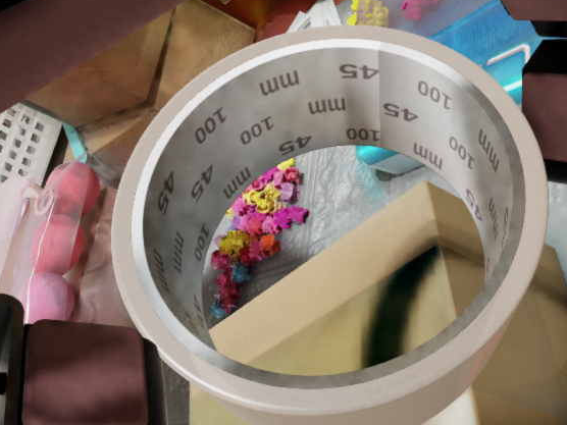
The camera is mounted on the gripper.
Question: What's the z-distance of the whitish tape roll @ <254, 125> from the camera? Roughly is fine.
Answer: around 20 centimeters

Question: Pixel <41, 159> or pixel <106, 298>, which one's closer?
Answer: pixel <106, 298>

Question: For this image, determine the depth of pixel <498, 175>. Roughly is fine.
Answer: around 17 centimeters

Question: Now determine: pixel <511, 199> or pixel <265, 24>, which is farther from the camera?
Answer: pixel <265, 24>

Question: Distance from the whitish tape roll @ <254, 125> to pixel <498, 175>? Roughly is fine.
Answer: around 6 centimeters

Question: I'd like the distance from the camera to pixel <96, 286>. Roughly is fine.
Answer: around 59 centimeters

